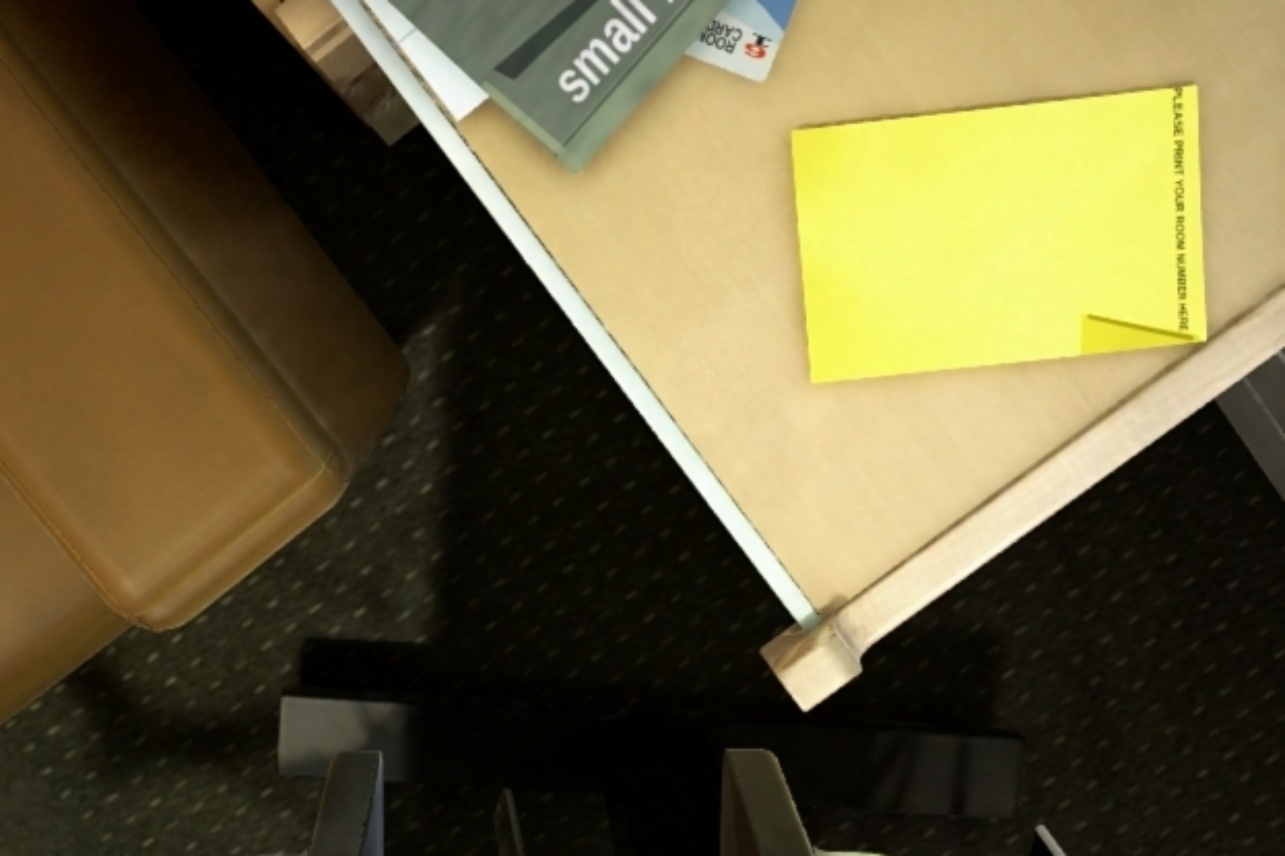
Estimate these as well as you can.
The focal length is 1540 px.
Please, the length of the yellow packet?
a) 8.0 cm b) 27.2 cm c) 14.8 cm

c

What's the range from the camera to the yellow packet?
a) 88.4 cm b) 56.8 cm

b

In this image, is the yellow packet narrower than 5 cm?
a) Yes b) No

b

